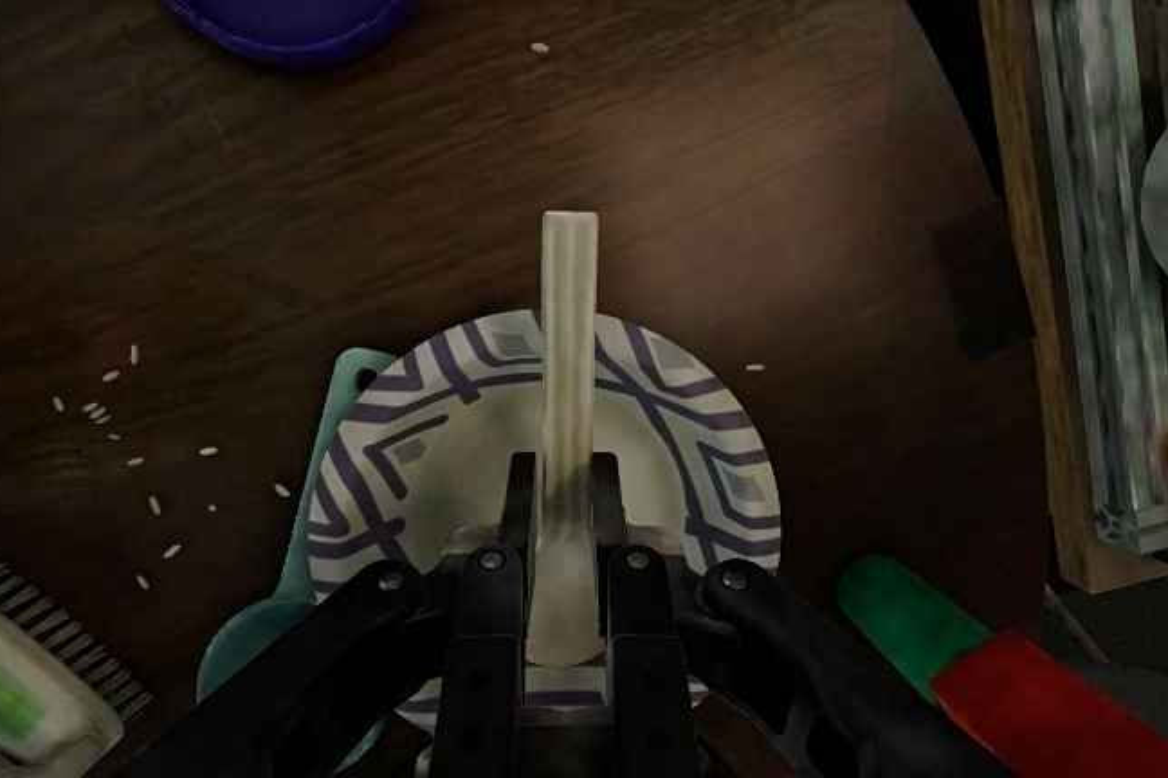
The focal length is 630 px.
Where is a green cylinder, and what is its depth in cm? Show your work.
Location: (925, 629)
Edge pixels: (885, 657), (938, 590)
Size in pixels = √((938 − 885)² + (657 − 590)²) = 85 px
Physical size ≈ 2.9 cm
Distance = focal length × physical size / size in pixels = 630 × 2.9 / 85 = 21.5 cm
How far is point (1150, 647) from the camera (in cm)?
148.3
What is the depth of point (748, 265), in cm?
22.3
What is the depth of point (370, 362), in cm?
21.6
